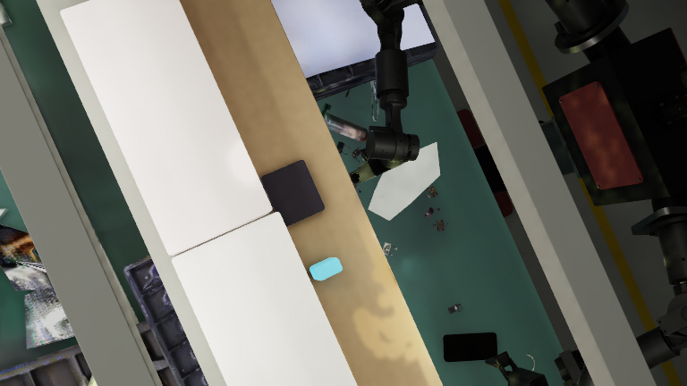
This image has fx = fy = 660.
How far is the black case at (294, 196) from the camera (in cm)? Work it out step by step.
Real size: about 10.2 cm
Opposite edges: (281, 168), (304, 218)
Apparent size = sqrt((304 - 281)^2 + (218 - 168)^2) = 55 px
Depth = focal length * real size / apparent size = 660 * 10.2 / 55 = 122.4 cm
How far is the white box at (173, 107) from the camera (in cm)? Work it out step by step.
Real size: about 18.9 cm
Opposite edges: (114, 134), (218, 88)
Apparent size = sqrt((218 - 114)^2 + (134 - 88)^2) = 114 px
Depth = focal length * real size / apparent size = 660 * 18.9 / 114 = 109.4 cm
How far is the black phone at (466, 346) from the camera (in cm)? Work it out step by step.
Real size: about 15.6 cm
Opposite edges: (443, 348), (497, 345)
Apparent size = sqrt((497 - 443)^2 + (348 - 345)^2) = 54 px
Depth = focal length * real size / apparent size = 660 * 15.6 / 54 = 190.7 cm
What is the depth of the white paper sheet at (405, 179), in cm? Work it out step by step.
Real size: about 25.7 cm
Opposite edges: (372, 211), (437, 151)
Apparent size = sqrt((437 - 372)^2 + (211 - 151)^2) = 88 px
Depth = focal length * real size / apparent size = 660 * 25.7 / 88 = 192.8 cm
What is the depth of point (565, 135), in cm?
157.3
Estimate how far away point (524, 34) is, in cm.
279.6
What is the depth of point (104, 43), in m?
1.108
